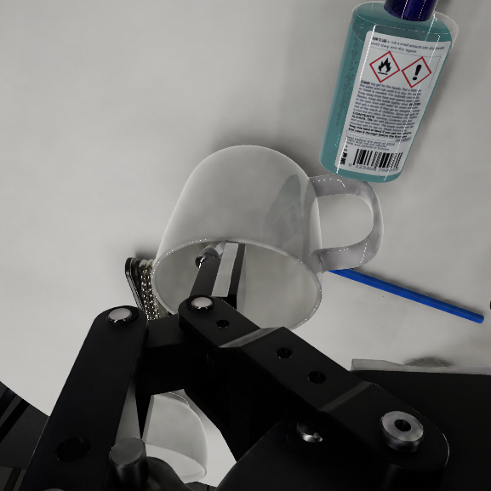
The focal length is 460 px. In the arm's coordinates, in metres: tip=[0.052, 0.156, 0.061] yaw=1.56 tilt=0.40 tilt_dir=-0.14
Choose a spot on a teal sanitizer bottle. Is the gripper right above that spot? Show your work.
Teal sanitizer bottle: at (384, 69)
Spot straight below the gripper: (354, 115)
Error right in the image ≈ 0.010 m
Error up in the image ≈ 0.025 m
Image right, in the arm's axes = (cos(yaw), sin(yaw)) = (cos(1.56), sin(1.56)) = (0.011, 1.000)
Image up, in the arm's axes = (-sin(yaw), cos(yaw)) = (-1.000, 0.011)
Move = error right × image right + error up × image up = 0.010 × (0.011, 1.000) + 0.025 × (-1.000, 0.011) = (-0.025, 0.010) m
Target = tip + move = (0.052, 0.156) + (-0.025, 0.010) = (0.027, 0.166) m
Length of the move = √((-0.025)² + 0.010²) = 0.027 m
Lined up (within 0.02 m)? 0.027 ≥ 0.02, so no
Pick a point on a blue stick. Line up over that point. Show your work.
Blue stick: at (366, 277)
Spot straight below the gripper: (354, 115)
Error right in the image ≈ 0.036 m
Error up in the image ≈ -0.160 m
Image right, in the arm's axes = (cos(yaw), sin(yaw)) = (cos(1.56), sin(1.56)) = (0.011, 1.000)
Image up, in the arm's axes = (-sin(yaw), cos(yaw)) = (-1.000, 0.011)
Move = error right × image right + error up × image up = 0.036 × (0.011, 1.000) + (-0.160) × (-1.000, 0.011) = (0.160, 0.034) m
Target = tip + move = (0.052, 0.156) + (0.160, 0.034) = (0.212, 0.190) m
Length of the move = √(0.160² + 0.034²) = 0.164 m
Lined up already (within 0.02 m)? 0.164 ≥ 0.02, so no
